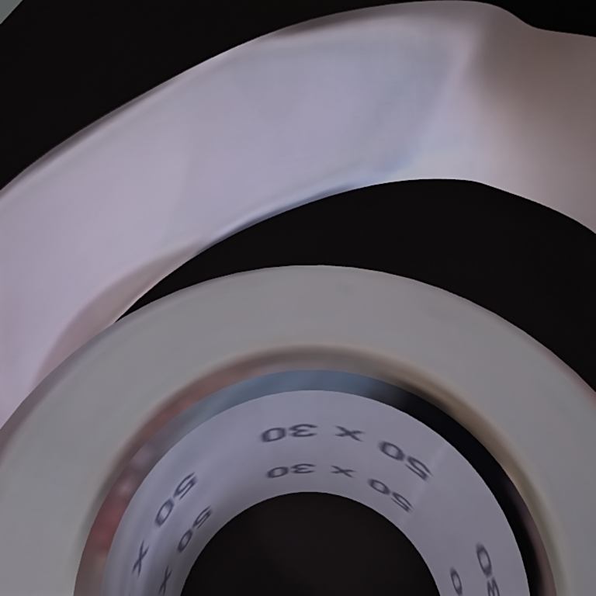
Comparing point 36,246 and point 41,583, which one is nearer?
point 41,583

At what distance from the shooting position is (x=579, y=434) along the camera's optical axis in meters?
0.082

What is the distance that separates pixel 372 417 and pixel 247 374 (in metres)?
0.019

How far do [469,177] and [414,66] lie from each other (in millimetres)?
40

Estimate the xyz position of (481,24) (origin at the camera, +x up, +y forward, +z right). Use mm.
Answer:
(56, 132, 37)

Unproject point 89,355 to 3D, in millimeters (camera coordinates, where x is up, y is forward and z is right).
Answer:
(-8, 89, -29)

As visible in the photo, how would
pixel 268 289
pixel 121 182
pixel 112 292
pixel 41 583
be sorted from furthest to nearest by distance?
pixel 112 292, pixel 121 182, pixel 268 289, pixel 41 583

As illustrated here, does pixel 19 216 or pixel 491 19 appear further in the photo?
pixel 491 19

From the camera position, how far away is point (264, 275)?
9.6 cm

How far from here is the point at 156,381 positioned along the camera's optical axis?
0.087 meters

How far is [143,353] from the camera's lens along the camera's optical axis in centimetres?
8.9

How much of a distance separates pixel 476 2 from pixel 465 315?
0.236 feet

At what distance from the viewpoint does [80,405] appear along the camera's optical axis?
3.35 inches

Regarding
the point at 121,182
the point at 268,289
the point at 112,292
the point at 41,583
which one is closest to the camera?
the point at 41,583

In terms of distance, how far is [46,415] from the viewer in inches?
3.32

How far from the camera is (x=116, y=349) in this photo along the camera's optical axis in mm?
89

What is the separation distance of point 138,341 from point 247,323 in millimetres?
15

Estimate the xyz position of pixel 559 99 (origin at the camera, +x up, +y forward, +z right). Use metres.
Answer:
(0.043, 0.140, 0.056)

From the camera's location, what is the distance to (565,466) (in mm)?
80

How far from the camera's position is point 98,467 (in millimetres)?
81

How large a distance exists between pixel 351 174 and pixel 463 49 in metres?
0.040

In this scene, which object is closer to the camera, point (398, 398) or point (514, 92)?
point (398, 398)

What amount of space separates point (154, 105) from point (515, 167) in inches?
3.61
